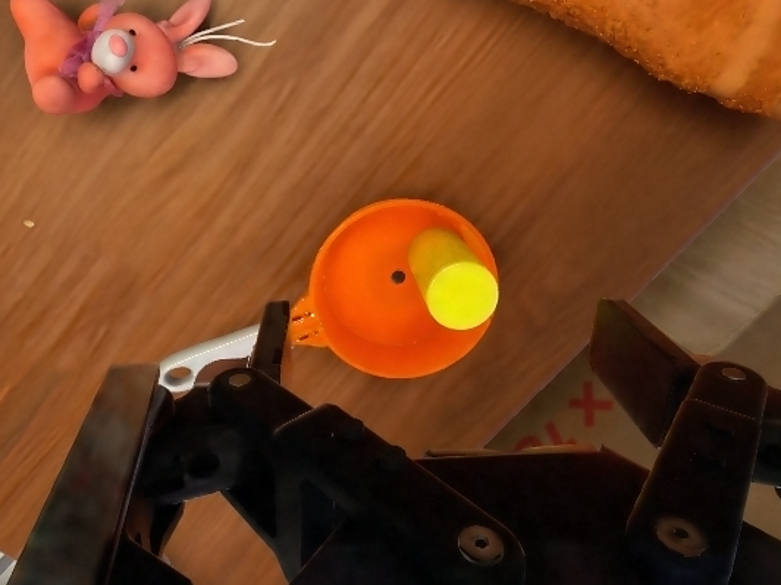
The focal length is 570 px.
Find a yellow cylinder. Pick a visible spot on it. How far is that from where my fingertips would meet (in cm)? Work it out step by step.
Where the fingertips would meet: at (436, 306), depth ≈ 17.1 cm
Yellow cylinder: at (444, 260), depth ≈ 23.2 cm
Ahead = object depth - fingertip depth = 23.2 - 17.1 = 6.1 cm
Right of the fingertips ≈ 1.3 cm
Down from the fingertips ≈ -1.4 cm
Straight-line distance = √(ahead² + right² + down²) = √(6.1² + 1.3² + (-1.4)²) = 6.4 cm
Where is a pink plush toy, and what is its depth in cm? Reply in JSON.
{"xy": [94, 66], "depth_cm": 22.4}
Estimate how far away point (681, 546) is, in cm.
7.0
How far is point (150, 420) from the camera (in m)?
0.098
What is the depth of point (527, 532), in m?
0.080
